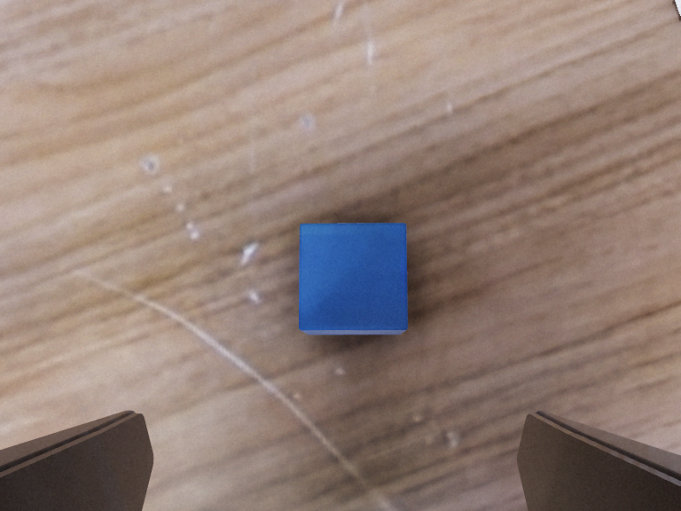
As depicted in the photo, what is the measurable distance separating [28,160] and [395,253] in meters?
0.110

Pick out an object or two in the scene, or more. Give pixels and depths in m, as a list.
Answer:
- blue block (371, 292): 0.169 m

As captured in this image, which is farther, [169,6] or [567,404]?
[169,6]

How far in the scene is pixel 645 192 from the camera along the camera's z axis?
197 millimetres

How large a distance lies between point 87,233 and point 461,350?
0.108 m

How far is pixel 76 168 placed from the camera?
7.99 inches

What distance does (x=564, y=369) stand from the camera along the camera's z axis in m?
0.191

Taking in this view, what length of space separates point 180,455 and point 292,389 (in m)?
0.034

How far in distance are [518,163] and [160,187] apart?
0.100 m

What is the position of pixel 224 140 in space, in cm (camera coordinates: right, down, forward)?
(-3.3, -3.2, 20.3)

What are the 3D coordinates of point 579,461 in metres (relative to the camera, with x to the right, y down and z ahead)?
(0.028, 0.025, 0.086)

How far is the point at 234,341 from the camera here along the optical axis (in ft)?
0.638

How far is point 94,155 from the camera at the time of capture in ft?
0.667

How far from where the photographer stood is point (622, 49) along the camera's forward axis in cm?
20.4

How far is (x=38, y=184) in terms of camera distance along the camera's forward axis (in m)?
0.203

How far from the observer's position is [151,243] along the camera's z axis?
0.199 metres
